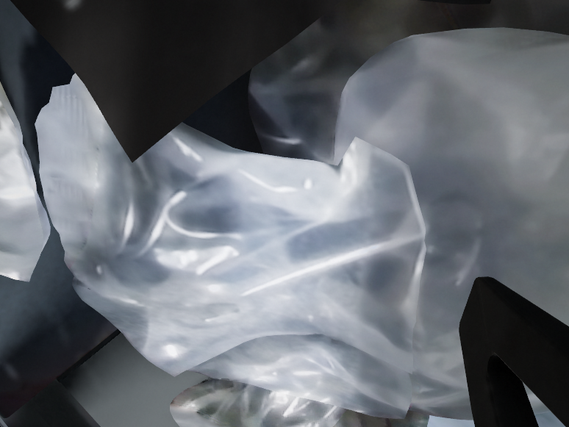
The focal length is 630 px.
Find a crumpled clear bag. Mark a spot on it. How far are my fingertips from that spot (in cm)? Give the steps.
Where the fingertips would meet: at (233, 297), depth ≈ 11.9 cm
Crumpled clear bag: at (209, 245), depth ≈ 23.3 cm
Forward = object depth - fingertip depth = 23.3 - 11.9 = 11.4 cm
Right of the fingertips ≈ -1.5 cm
Down from the fingertips ≈ -1.7 cm
Total distance = √(forward² + right² + down²) = √(11.4² + (-1.5)² + (-1.7)²) = 11.6 cm
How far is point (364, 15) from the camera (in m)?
0.261
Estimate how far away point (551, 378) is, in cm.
9.0
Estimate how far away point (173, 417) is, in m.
0.416
